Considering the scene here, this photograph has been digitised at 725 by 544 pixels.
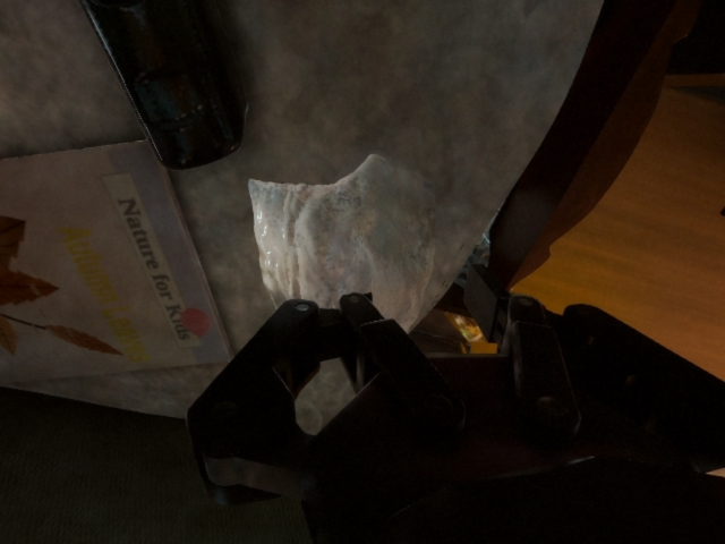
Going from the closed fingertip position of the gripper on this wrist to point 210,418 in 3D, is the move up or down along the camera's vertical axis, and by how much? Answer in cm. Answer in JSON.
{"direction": "down", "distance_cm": 2.9}

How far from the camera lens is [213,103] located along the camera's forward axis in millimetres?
139

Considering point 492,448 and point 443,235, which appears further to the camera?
point 443,235

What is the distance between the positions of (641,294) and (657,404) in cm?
101.0

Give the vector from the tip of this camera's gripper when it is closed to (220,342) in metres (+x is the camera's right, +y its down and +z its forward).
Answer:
(-0.124, 0.045, 0.055)

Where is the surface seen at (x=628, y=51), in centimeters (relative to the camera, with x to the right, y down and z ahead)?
(23.4, -19.4, 30.1)

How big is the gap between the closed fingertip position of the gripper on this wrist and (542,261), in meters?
0.263

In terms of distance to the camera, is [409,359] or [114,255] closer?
[409,359]

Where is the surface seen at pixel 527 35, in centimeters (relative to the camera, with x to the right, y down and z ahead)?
(7.4, -10.6, 15.3)

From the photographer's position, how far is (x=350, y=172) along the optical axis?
182 mm

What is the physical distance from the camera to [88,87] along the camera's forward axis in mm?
161

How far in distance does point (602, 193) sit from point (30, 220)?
449 mm

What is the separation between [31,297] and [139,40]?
180 millimetres

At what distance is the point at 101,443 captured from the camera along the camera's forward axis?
239mm

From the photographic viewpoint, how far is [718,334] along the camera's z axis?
943 mm

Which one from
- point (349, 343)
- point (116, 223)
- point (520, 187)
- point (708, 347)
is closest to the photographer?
point (349, 343)

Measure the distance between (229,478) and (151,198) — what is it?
157mm

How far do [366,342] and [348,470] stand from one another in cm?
3.8

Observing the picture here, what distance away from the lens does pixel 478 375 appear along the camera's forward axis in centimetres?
9.2

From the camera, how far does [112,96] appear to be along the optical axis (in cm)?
16.3

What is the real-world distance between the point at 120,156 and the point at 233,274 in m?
0.083

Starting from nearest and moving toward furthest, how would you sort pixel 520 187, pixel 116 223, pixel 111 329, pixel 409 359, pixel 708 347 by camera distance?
pixel 409 359 < pixel 116 223 < pixel 111 329 < pixel 520 187 < pixel 708 347

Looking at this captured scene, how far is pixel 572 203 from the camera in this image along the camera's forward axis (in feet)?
1.126

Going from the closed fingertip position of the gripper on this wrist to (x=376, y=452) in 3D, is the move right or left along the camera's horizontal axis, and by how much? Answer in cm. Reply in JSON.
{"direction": "left", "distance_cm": 2.5}

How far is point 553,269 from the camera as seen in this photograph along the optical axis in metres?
0.836

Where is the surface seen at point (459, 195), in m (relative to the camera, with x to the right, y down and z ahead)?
(0.053, -0.042, 0.188)

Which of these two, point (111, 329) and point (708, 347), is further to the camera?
point (708, 347)
